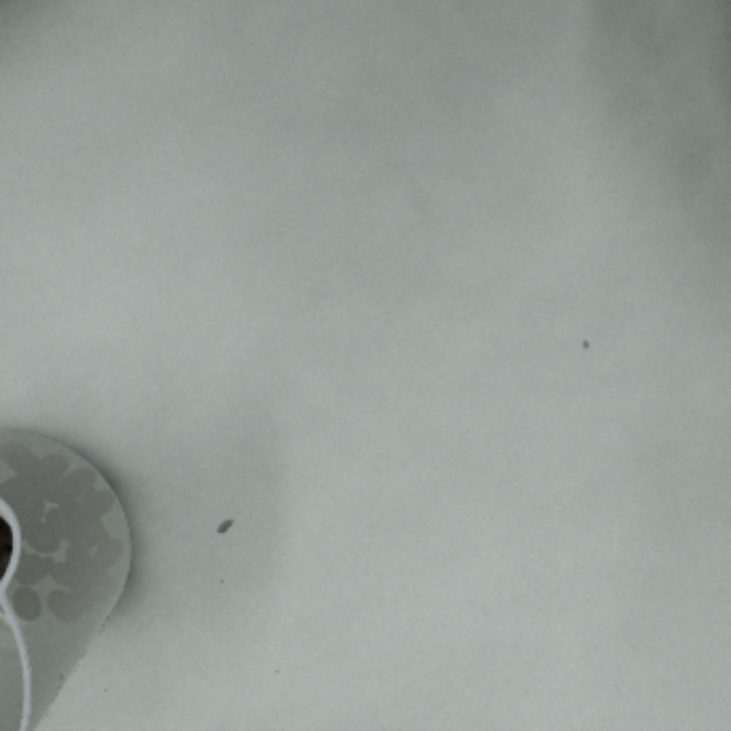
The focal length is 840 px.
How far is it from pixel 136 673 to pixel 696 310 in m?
0.20

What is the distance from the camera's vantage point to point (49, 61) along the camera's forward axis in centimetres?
24.2

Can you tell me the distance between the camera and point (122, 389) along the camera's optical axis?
0.828ft

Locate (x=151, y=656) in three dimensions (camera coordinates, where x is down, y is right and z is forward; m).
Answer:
(0.090, -0.065, 0.262)

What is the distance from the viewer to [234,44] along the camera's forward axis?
23.8cm

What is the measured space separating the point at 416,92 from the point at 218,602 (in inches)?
6.28

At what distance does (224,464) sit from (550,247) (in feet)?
0.37

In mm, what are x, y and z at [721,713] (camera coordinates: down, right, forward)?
(110, 113, 251)

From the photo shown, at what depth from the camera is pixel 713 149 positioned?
0.758 feet

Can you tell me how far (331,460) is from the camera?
25.0 centimetres

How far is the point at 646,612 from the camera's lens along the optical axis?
9.80 inches

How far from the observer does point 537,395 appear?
0.798 feet

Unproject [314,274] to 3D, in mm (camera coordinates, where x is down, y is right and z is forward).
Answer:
(-25, -14, 244)

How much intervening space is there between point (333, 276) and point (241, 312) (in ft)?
0.09

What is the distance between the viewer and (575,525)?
0.25 m

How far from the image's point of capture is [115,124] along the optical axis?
243 mm

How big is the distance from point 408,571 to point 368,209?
10.7cm
